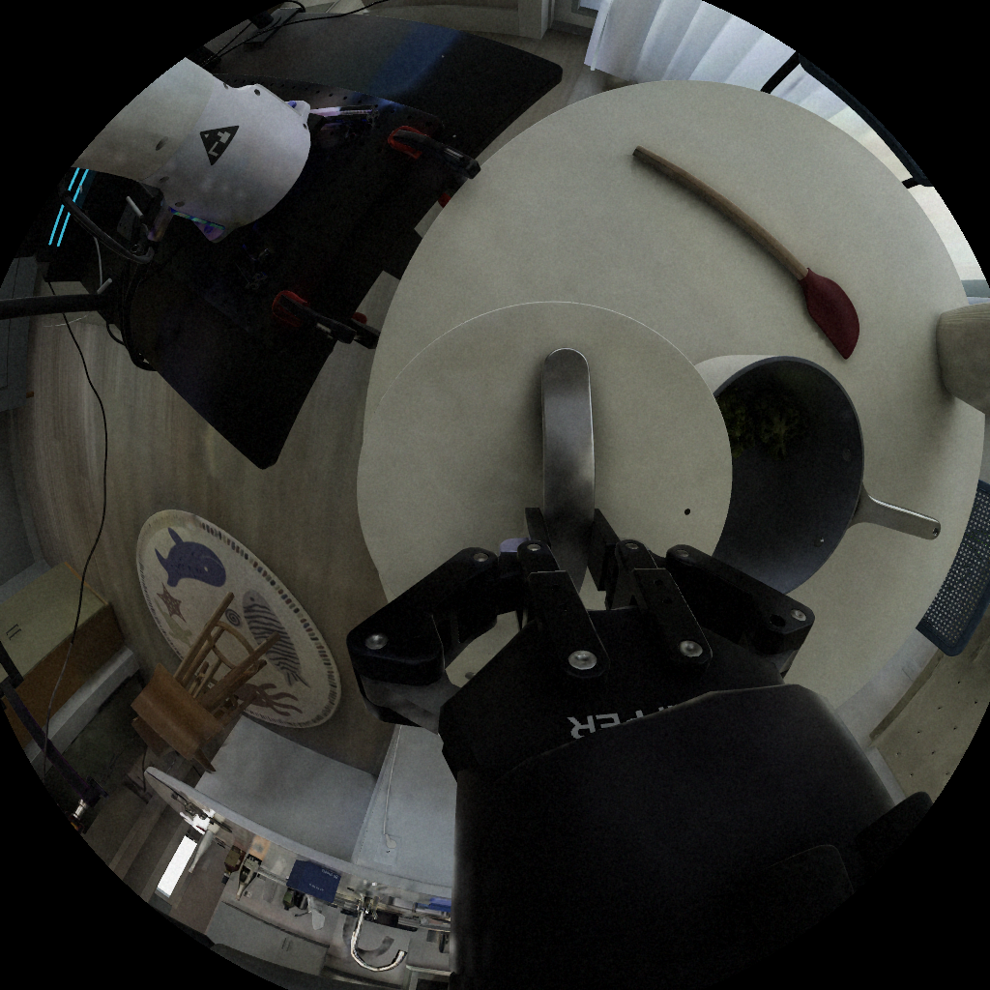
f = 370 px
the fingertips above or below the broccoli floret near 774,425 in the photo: below
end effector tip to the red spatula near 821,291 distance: 0.396 meters
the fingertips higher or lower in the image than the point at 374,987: higher
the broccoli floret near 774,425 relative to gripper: right: 0.227 meters; up: 0.039 meters; forward: 0.120 meters
